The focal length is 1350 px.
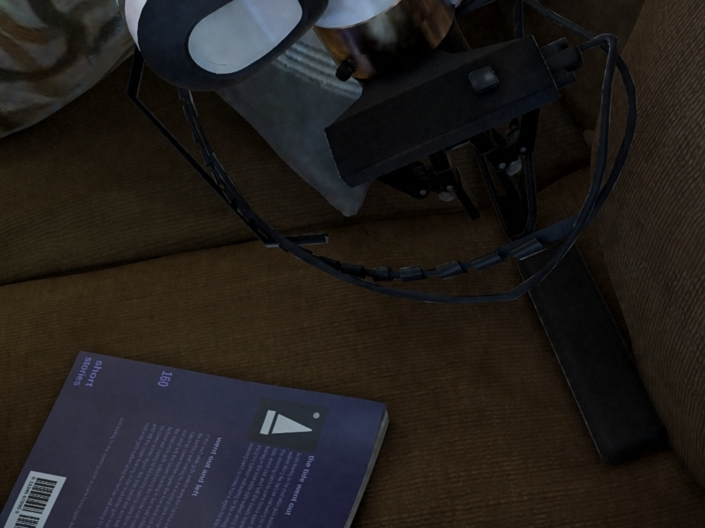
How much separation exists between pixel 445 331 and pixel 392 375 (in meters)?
0.058

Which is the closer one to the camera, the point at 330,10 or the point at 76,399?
the point at 330,10

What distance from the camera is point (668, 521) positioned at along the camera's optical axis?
2.833ft

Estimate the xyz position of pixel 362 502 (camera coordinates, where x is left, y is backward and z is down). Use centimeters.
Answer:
(-0.7, -89.2, 15.8)

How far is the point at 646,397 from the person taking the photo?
0.905 metres

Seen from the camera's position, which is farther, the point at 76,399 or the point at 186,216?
the point at 186,216

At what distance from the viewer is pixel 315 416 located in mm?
922

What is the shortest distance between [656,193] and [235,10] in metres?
0.273

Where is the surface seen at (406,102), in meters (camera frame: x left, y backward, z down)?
(-0.033, -0.818, -0.098)

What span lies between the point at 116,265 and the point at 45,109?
149 mm

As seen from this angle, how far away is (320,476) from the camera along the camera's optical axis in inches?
35.20

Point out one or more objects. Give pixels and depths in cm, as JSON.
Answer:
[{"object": "dark remote", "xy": [566, 301], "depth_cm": 98.8}]

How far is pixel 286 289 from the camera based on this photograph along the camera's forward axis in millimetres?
1023

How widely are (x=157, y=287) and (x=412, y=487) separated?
0.277 m

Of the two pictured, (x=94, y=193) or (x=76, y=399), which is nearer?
(x=76, y=399)

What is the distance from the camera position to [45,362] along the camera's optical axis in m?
1.003

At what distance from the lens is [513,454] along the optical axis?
90.6 centimetres

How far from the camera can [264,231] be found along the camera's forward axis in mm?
885
